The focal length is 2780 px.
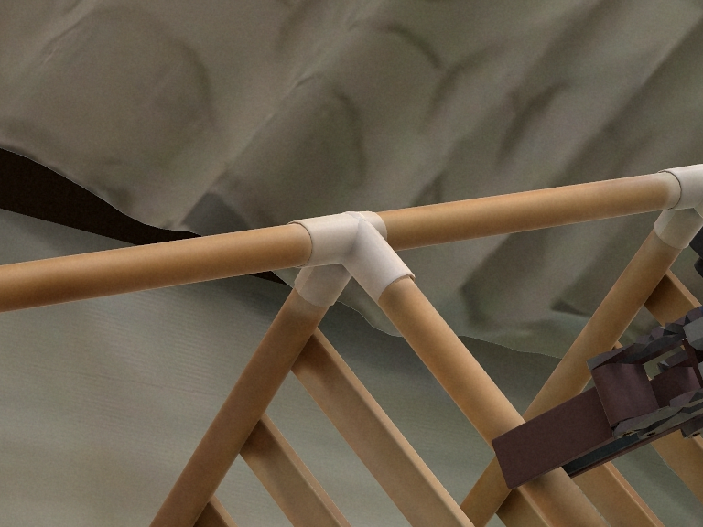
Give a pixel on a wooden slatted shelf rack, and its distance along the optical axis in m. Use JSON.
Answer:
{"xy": [382, 452], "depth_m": 1.166}

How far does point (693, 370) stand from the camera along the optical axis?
1095mm

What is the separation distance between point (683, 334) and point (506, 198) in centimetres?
20.1

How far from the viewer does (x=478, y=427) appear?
3.650ft

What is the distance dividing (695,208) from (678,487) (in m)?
1.255

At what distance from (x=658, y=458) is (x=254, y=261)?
1.526 m

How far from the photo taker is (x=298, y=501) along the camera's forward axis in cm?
120.3

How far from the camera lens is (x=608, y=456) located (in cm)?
109.9

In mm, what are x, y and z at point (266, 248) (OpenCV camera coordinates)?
(-34, -6, 1115)

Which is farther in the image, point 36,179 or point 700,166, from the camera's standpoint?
point 36,179

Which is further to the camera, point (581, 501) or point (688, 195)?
point (688, 195)

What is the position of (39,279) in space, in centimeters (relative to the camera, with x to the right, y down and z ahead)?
(-11.6, 0.6, 103.1)

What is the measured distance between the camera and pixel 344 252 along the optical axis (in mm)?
1148

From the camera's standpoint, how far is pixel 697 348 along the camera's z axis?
1035mm

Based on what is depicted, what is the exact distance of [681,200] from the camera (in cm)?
131.9

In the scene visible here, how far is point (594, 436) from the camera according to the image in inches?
42.02

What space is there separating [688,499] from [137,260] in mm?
1556

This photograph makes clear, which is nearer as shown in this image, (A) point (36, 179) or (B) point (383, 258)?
(B) point (383, 258)
